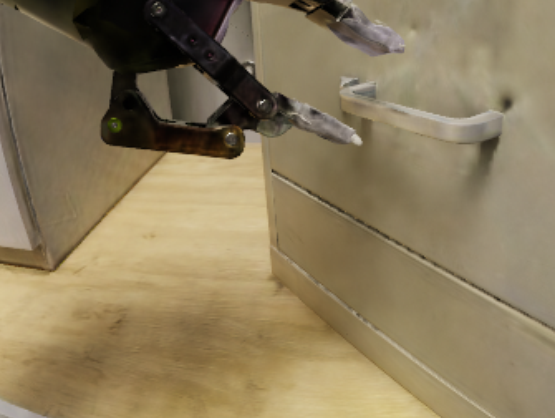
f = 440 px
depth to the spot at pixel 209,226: 0.57 m.
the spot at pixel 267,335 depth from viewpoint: 0.39 m.
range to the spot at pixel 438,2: 0.19 m.
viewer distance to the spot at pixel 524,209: 0.19 m.
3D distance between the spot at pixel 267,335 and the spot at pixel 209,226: 0.22 m.
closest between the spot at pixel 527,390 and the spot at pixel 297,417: The spot at pixel 527,390.
